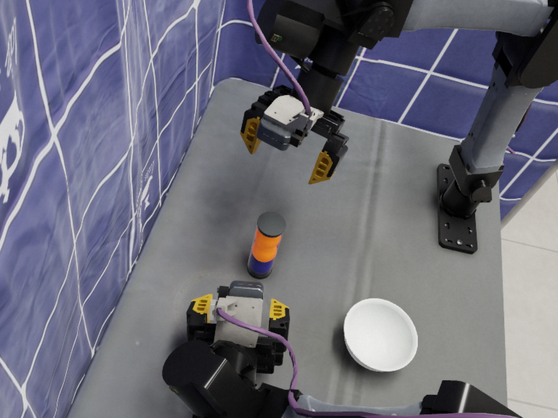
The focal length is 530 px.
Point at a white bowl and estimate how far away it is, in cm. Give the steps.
Position in the image: (389, 337)
Opposite edges: (380, 298), (380, 371)
Size in the image = 371 - 298 = 73 px
Actual size ~ 11.3 cm
Distance from the camera = focal length * actual size / size in the image = 530 * 11.3 / 73 = 82.0 cm
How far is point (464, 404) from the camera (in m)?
0.382
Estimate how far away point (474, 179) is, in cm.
88.5
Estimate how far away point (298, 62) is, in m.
0.649
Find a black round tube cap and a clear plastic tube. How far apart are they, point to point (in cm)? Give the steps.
Black round tube cap: at (269, 226), depth ~ 75.5 cm
Clear plastic tube: at (254, 267), depth ~ 83.0 cm
Offset across the image ~ 7.1 cm
Depth offset = 83.0 - 75.5 = 7.5 cm
Distance = sqrt(offset across the image**2 + depth offset**2) = sqrt(7.1**2 + 7.5**2) = 10.3 cm
